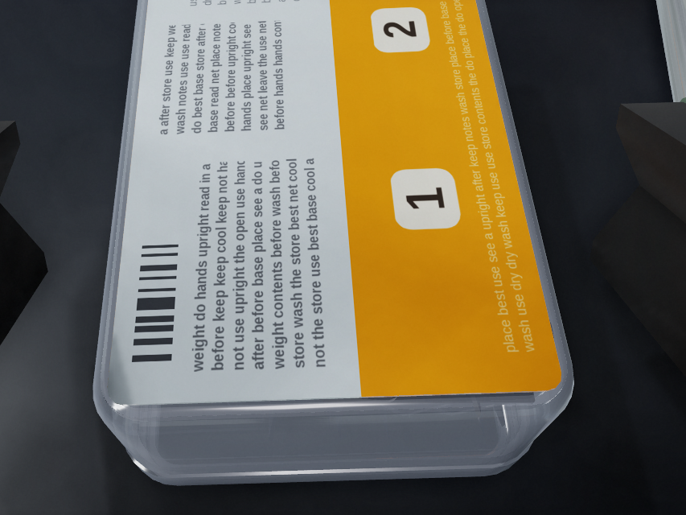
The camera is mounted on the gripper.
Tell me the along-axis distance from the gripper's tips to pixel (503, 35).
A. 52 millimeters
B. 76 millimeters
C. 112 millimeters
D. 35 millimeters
A

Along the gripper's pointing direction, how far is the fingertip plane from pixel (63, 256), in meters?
0.011 meters

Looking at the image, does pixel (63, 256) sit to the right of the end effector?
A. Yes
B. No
B

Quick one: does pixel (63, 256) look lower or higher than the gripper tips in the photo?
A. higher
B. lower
B

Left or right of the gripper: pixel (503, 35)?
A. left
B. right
B

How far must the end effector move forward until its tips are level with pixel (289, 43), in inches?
0.3 inches

